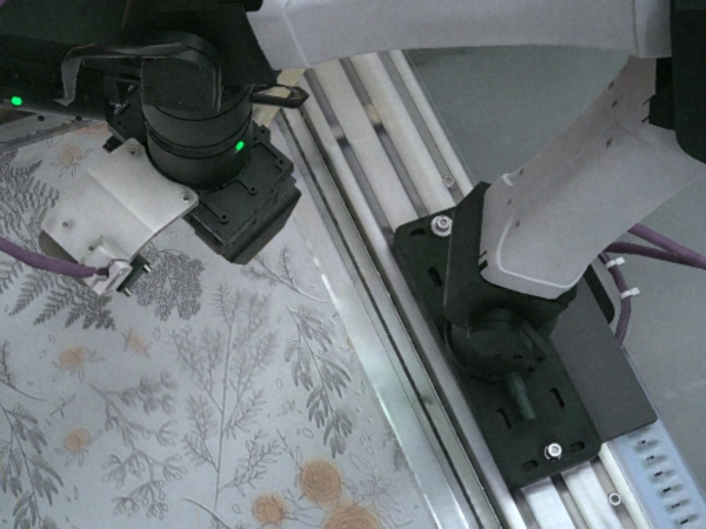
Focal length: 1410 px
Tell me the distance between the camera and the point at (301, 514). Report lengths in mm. 908 mm
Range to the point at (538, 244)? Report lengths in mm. 773 mm
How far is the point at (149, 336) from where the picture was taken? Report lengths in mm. 950 mm
